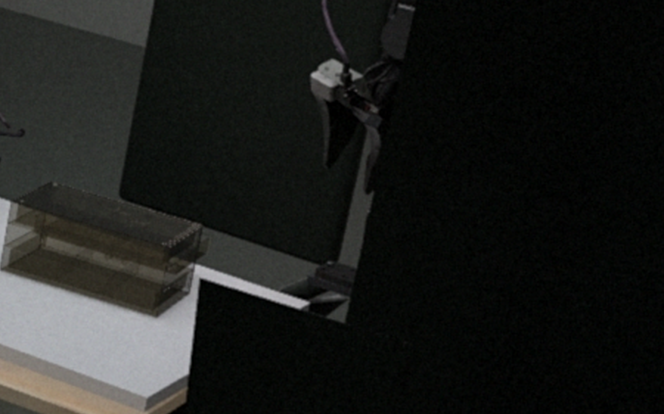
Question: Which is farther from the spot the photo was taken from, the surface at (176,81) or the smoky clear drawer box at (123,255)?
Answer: surface at (176,81)

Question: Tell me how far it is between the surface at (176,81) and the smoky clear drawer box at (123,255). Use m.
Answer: 0.89

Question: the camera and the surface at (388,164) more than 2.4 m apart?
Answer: No

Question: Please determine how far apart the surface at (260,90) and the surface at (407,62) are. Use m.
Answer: 1.78

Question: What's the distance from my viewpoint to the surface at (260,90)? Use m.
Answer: 3.47

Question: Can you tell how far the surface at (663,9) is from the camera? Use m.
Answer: 1.66

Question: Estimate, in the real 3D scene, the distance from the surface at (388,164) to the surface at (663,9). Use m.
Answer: 0.27

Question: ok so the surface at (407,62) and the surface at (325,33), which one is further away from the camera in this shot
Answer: surface at (325,33)

